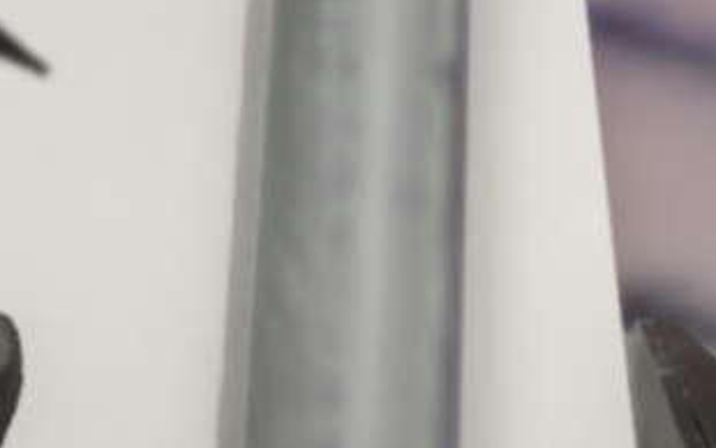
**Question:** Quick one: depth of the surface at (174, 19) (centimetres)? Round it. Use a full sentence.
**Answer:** The camera sees the surface at (174, 19) at a depth of 14 cm.

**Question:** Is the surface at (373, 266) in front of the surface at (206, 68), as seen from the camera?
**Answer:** yes

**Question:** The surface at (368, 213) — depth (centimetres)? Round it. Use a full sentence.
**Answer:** The range from the camera to the surface at (368, 213) is 12 cm.

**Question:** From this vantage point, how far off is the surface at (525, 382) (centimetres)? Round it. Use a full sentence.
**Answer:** From the lens, the surface at (525, 382) is about 13 cm away.

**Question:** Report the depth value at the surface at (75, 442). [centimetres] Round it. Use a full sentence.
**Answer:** From where the picture was taken, the surface at (75, 442) is about 14 cm away.

